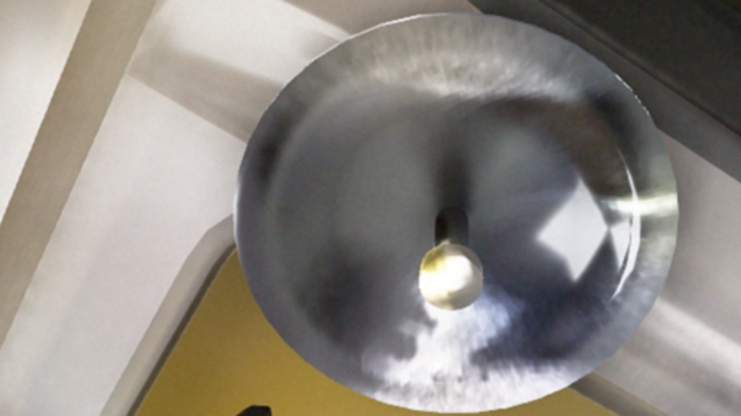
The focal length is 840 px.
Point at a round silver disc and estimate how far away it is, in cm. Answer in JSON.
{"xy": [514, 194], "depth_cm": 14.7}
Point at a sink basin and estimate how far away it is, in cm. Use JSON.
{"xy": [187, 295], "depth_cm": 16.9}
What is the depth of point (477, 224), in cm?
15.1
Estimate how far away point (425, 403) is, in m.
0.163
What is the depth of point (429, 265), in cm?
13.0
